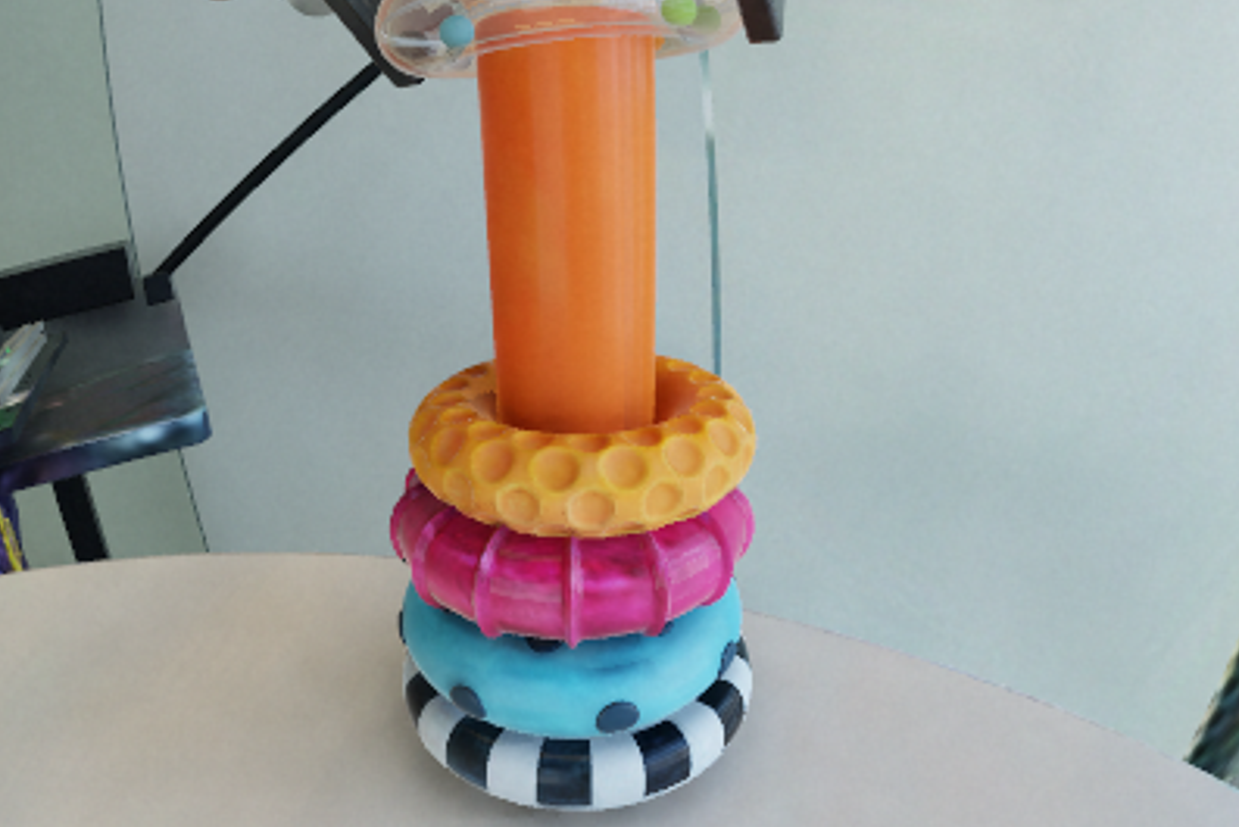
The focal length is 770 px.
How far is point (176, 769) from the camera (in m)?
0.219
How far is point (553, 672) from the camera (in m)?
0.175
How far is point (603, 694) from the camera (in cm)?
17.4
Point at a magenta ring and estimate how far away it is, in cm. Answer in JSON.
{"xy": [594, 575], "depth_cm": 16.4}
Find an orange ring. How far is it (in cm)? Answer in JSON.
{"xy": [607, 469], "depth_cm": 15.8}
